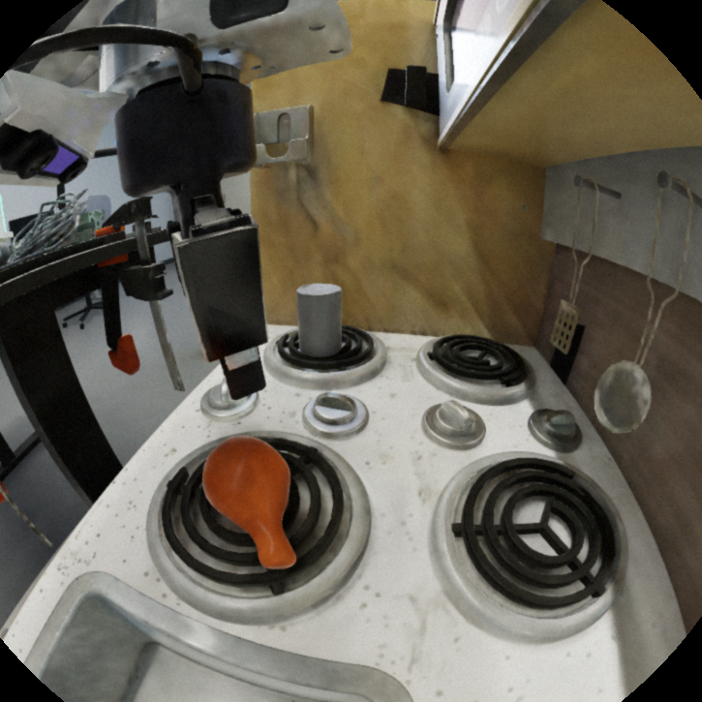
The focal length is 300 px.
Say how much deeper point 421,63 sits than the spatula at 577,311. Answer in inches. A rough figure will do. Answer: By about 2 in.
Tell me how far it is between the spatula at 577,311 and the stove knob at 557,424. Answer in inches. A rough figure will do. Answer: 4 in or so.
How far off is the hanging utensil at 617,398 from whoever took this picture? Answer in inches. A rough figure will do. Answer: 5 in.
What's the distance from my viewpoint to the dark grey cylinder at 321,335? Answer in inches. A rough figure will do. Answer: About 11 in.
